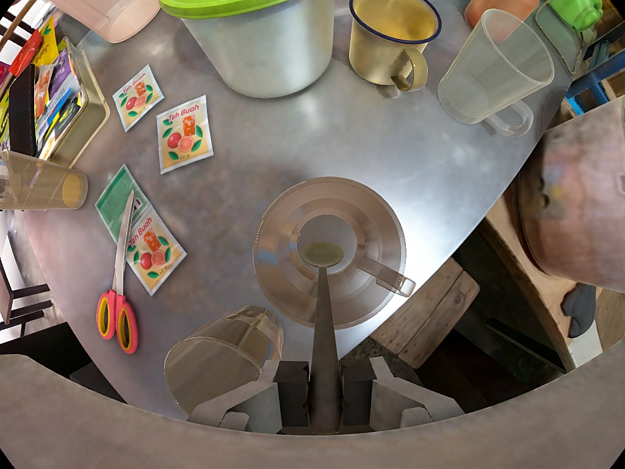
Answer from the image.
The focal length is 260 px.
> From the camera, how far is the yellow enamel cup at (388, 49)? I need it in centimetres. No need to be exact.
It's roughly 18 cm from the lens.
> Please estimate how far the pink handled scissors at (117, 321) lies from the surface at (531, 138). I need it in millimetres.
The distance is about 566 mm.
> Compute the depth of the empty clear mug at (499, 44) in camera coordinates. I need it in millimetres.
Maybe 158 mm.
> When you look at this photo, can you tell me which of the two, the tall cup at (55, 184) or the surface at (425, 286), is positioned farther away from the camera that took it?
The surface at (425, 286) is more distant.
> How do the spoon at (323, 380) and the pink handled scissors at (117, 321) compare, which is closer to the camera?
That's the spoon.
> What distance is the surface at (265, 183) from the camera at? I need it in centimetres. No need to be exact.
25 cm, roughly.
